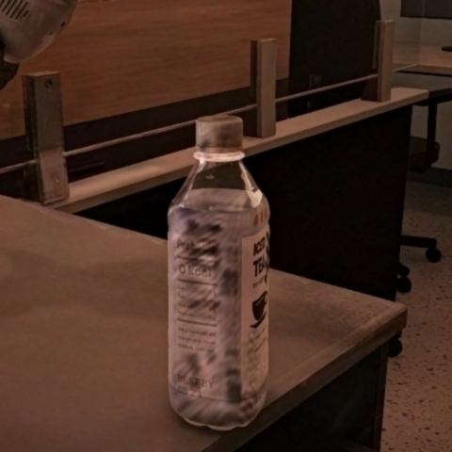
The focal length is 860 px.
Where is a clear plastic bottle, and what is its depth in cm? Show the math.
Location: (218, 269)
Edge pixels: (218, 153), (218, 430)
Size in the image = 430 - 153 = 277 px
Real size ≈ 18.2 cm
Depth = focal length · real size / size in the image = 860 · 18.2 / 277 = 56.5 cm
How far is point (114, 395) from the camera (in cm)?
61.9
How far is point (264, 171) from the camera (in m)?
1.892
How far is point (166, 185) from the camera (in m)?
1.630
